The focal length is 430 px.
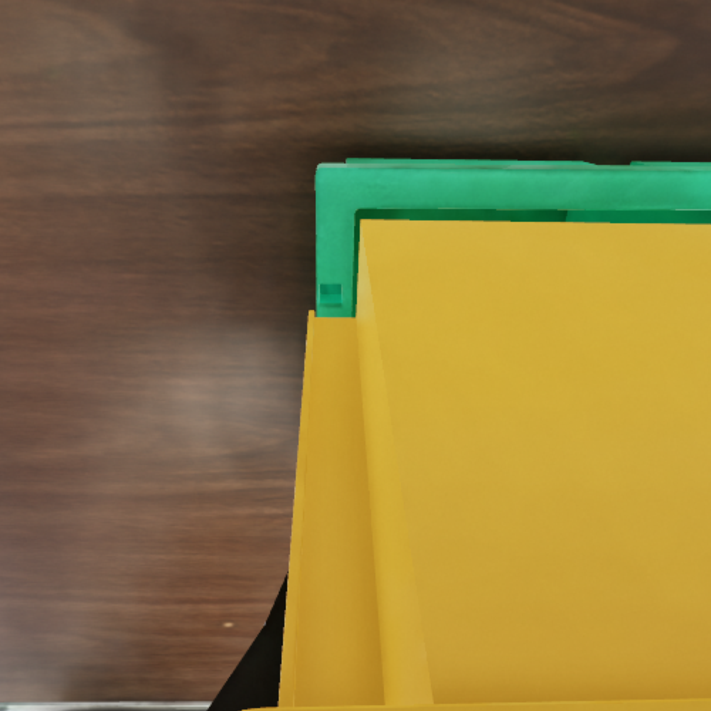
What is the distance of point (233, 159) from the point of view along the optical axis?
167 millimetres

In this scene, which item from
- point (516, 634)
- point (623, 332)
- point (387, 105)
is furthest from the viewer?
point (387, 105)

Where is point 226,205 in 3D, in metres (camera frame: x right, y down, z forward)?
(-0.056, -0.068, 0.177)

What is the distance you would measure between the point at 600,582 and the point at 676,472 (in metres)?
0.012

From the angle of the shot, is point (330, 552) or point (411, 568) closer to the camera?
point (411, 568)

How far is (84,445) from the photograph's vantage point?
0.807 ft

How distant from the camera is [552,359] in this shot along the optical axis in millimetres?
45

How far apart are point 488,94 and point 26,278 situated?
8.61 inches

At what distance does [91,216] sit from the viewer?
0.579ft

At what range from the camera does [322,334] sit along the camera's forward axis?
8.4 centimetres

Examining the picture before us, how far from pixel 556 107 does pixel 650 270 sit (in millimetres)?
139

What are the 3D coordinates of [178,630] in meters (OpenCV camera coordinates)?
(-0.127, 0.187, 0.342)

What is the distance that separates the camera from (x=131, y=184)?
170 mm

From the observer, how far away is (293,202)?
0.178 meters

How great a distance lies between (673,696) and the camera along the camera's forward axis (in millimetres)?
24

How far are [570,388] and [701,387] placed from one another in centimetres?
1.2

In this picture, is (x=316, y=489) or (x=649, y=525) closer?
(x=649, y=525)

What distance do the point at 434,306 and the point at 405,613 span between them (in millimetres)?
32

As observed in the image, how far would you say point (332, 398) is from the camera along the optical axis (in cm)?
7.0

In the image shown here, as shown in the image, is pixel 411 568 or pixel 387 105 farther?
pixel 387 105

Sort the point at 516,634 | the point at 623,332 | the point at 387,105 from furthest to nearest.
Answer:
the point at 387,105 > the point at 623,332 > the point at 516,634

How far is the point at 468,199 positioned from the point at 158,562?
0.302m

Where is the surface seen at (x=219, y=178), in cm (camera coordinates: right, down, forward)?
(-5.8, -7.7, 17.0)
